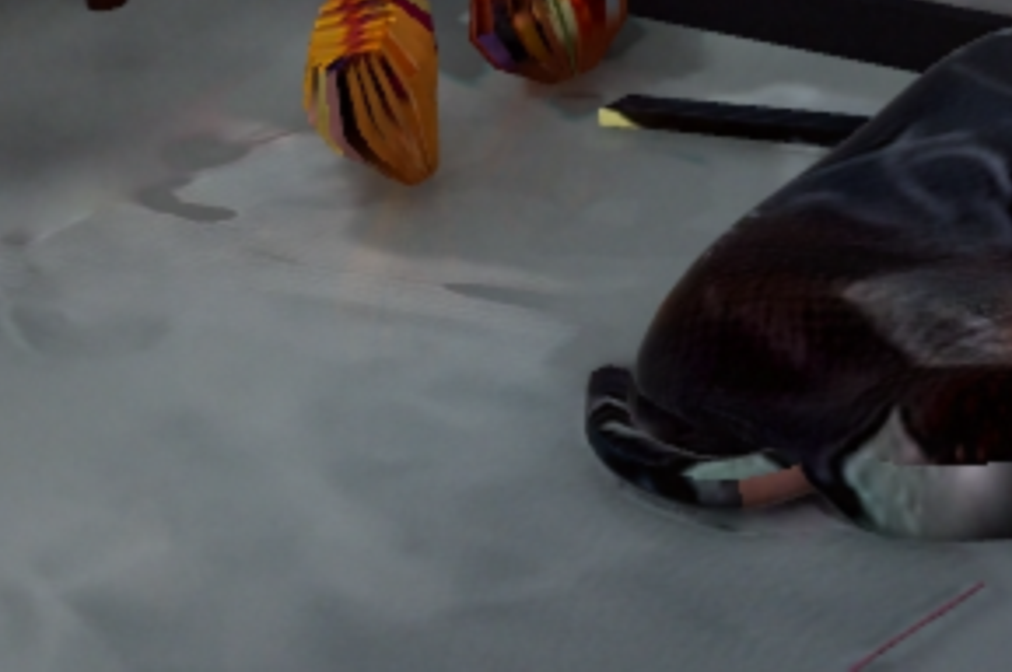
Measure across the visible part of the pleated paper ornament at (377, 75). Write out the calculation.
Physical size ≈ 9.1 cm
Edge pixels: (304, 75), (436, 75)
Size in the image = 436 - 304 = 132 px
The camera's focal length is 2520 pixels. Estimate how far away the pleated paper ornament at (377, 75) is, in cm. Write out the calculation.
Distance from the camera = focal length * physical size / size in the image = 2520 * 9.1 / 132 = 173.7 cm
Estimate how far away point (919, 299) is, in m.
1.387
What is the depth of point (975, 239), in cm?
143.8
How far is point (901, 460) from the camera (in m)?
1.316
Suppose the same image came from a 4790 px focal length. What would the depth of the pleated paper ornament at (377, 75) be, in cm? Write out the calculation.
Distance from the camera = focal length * physical size / size in the image = 4790 * 9.1 / 132 = 330.2 cm
